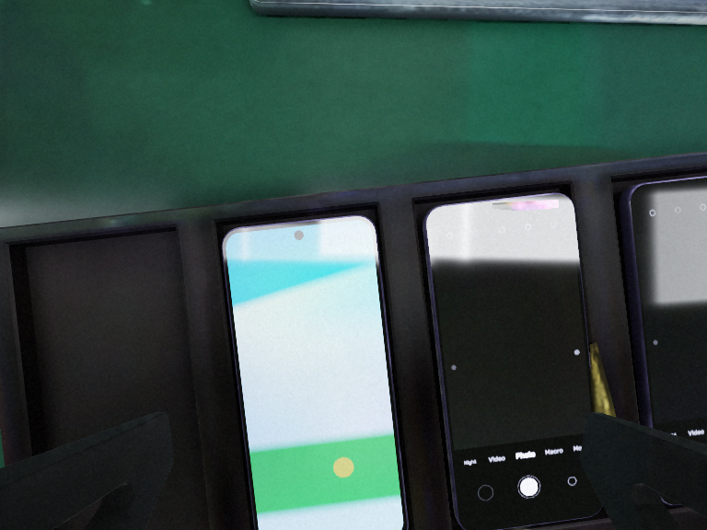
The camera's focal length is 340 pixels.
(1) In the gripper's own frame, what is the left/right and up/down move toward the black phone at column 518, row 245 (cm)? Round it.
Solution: 8 centimetres right, then 3 centimetres up
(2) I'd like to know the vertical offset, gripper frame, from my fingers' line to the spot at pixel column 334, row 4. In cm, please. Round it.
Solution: 15 centimetres up
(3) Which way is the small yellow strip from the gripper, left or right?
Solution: right
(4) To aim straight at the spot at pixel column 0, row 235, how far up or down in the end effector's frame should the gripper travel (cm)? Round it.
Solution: 4 centimetres up
